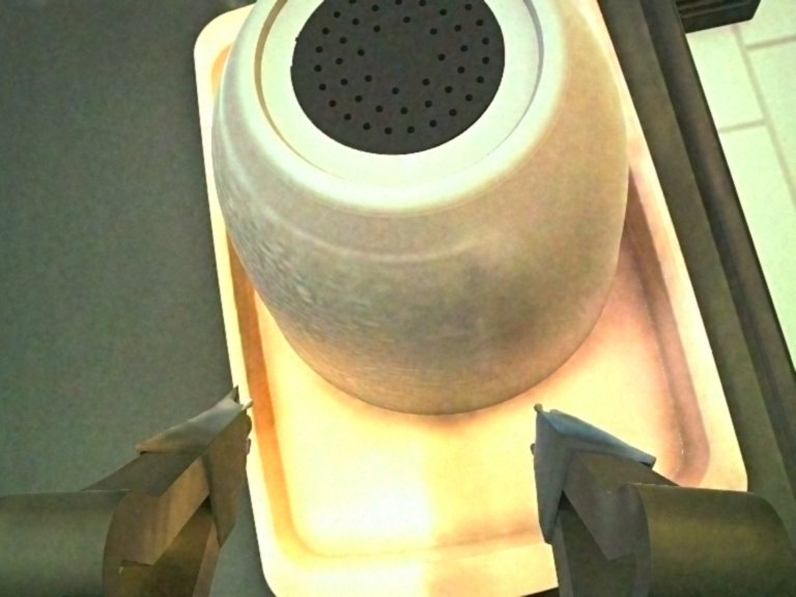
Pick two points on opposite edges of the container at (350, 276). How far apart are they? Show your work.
True size: about 10.1 cm
Edge pixels: (219, 207), (625, 207)
Size in pixels = 625 - 219 = 406 px
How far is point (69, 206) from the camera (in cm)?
31.5
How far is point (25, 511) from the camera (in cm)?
11.6
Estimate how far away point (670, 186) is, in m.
0.29
